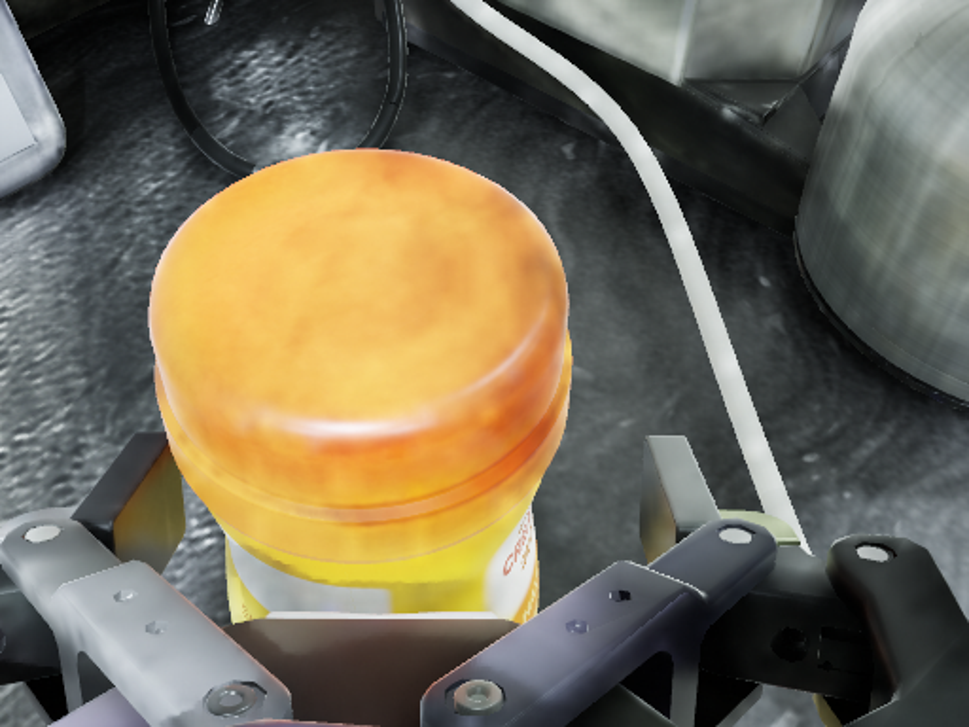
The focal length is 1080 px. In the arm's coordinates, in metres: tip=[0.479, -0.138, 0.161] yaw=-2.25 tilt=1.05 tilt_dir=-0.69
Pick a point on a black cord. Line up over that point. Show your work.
Black cord: at (159, 25)
Spot straight below the gripper: (426, 706)
Gap right in the image ≈ -0.139 m
Gap up in the image ≈ 0.328 m
Image right, in the arm's axes = (cos(yaw), sin(yaw)) = (cos(-2.25), sin(-2.25)) = (-0.628, -0.778)
Image up, in the arm's axes = (-sin(yaw), cos(yaw)) = (0.778, -0.628)
Move = gap right · image right + gap up · image up = -0.139 · (-0.628, -0.778) + 0.328 · (0.778, -0.628) = (0.342, -0.098) m
Goal = tip + move = (0.479, -0.138) + (0.342, -0.098) = (0.821, -0.236) m
Distance to move = √(0.342² + (-0.098)²) = 0.356 m
Lined up before the move (within 0.02 m)? 0.356 ≥ 0.02, so no
